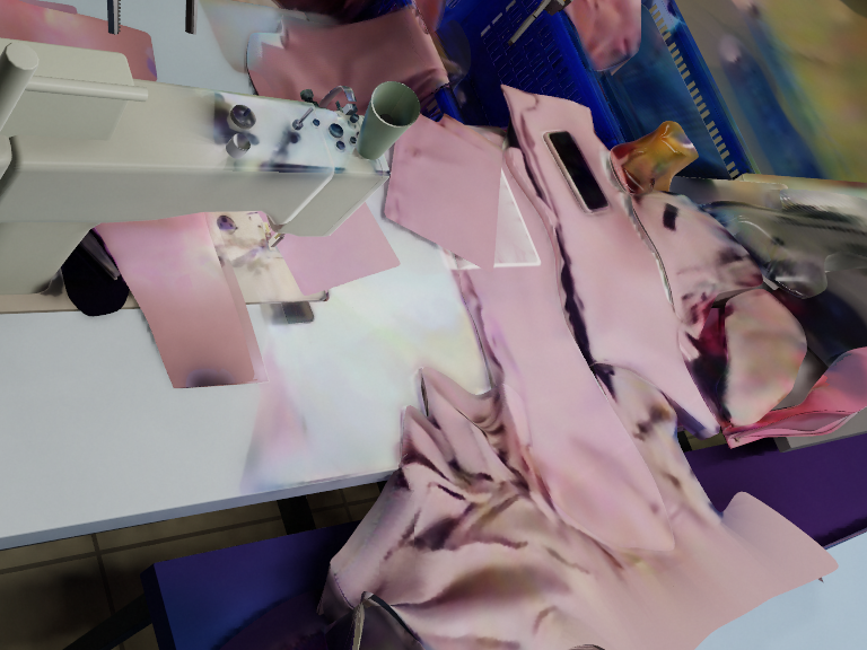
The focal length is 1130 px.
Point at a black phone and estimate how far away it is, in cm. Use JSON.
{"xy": [560, 143], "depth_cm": 183.6}
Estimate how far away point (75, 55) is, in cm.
96.9
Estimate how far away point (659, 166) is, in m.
1.870
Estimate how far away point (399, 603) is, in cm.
128.6
